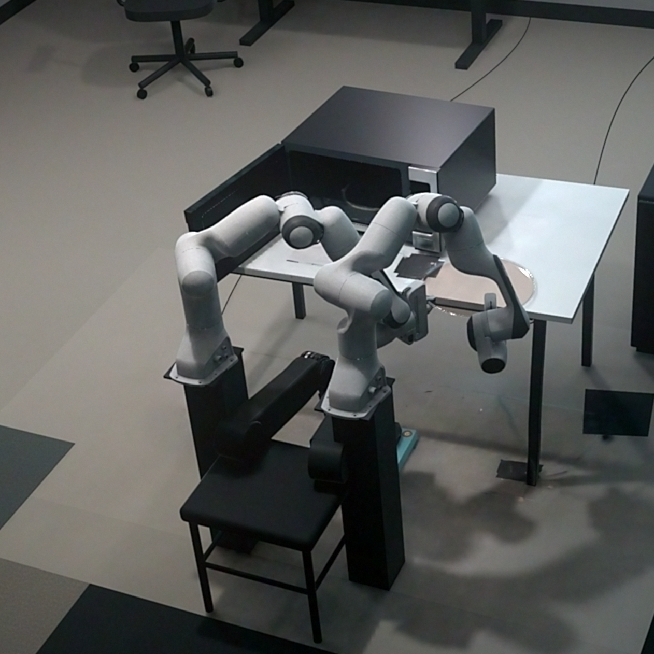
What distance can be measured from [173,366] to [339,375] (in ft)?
1.843

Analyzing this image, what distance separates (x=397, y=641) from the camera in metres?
4.314

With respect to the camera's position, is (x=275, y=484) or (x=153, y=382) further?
(x=153, y=382)

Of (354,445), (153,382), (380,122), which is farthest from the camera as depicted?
(153,382)

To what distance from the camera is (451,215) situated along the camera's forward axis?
3.910m

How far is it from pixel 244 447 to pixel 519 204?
134.8 cm

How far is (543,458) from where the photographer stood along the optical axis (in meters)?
4.941

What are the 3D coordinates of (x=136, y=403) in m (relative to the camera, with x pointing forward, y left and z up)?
(5.398, 0.728, -0.292)

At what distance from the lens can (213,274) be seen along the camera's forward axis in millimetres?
4046

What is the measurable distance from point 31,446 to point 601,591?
2153 millimetres

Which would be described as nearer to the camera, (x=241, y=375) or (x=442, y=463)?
(x=241, y=375)

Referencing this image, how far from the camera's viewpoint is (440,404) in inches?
206.10

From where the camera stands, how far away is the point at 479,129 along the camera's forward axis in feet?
15.407

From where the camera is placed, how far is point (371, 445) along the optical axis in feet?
13.601

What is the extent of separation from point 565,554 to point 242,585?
1.048 meters

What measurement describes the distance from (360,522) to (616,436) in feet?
3.775

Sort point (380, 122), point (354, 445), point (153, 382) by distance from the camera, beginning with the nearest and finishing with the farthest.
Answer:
point (354, 445), point (380, 122), point (153, 382)

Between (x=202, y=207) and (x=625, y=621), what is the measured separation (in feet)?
5.993

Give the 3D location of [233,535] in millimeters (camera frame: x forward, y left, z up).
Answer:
(4650, 308, -685)

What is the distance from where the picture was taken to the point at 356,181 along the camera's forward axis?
5027mm

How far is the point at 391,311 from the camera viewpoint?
4174 mm

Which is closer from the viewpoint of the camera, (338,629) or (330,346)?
(338,629)

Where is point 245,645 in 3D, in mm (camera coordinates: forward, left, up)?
(4347, 251, -981)
